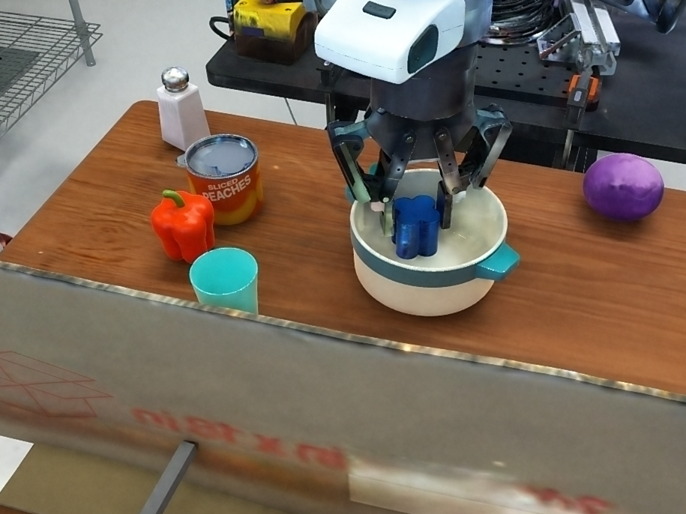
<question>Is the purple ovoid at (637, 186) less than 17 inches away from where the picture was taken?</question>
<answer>No.</answer>
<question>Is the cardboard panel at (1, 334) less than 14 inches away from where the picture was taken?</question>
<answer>No.</answer>
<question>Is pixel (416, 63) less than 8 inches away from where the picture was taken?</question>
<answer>No.</answer>
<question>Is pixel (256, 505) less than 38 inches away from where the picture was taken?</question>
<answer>Yes.</answer>
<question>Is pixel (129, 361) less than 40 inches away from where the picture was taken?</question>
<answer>Yes.</answer>
